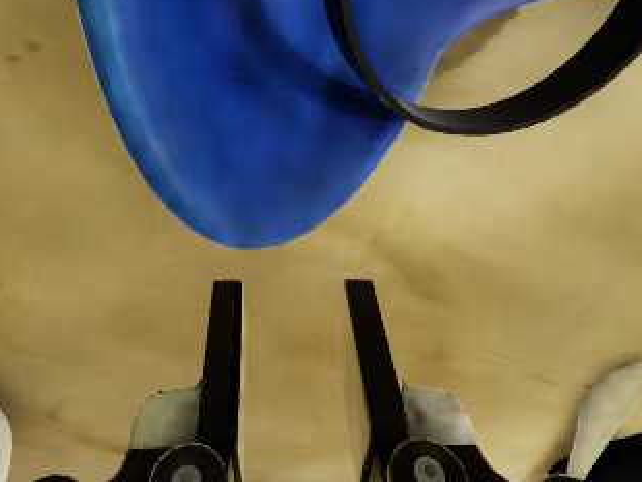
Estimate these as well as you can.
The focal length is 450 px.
How far away from the viewer does the point at (x=607, y=360) sit? No need to be exact. Don't use digits. Answer: Nineteen centimetres.
Where along the depth axis is the point at (x=185, y=3), counting from the camera? No need to be exact. Don't use digits. Answer: Seven centimetres.
Am I right that the point at (x=259, y=429) is closer to the camera than the point at (x=303, y=36), or not? (Y/N) Answer: N.
What's the depth of the point at (x=85, y=365) in this frame? No need to be exact. Don't use digits. Answer: Seventeen centimetres.
Along the viewing direction, how far away is the point at (x=249, y=185)? No need to be exact. Don't use digits. Answer: Seven centimetres.
Distance of the point at (x=21, y=452) from the lens? No need to be exact. Don't use digits. Answer: Twenty-one centimetres.
